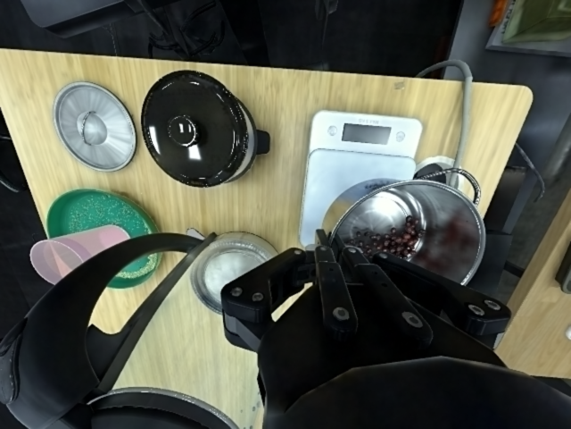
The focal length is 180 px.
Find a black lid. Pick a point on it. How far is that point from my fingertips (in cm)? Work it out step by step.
Where the fingertips would meet: pixel (326, 239), depth ≈ 16.7 cm
Black lid: pixel (174, 121), depth ≈ 17.9 cm
Forward = object depth − fingertip depth = 17.9 − 16.7 = 1.2 cm
Right of the fingertips ≈ -14.8 cm
Down from the fingertips ≈ -11.5 cm
Distance = √(forward² + right² + down²) = √(1.2² + (-14.8)² + (-11.5)²) = 18.8 cm
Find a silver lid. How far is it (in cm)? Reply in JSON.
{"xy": [99, 128], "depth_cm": 26.7}
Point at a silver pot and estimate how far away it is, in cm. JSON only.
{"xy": [455, 212], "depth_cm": 14.7}
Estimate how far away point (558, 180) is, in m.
1.022
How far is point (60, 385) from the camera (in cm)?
10.1
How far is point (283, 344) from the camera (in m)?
0.061
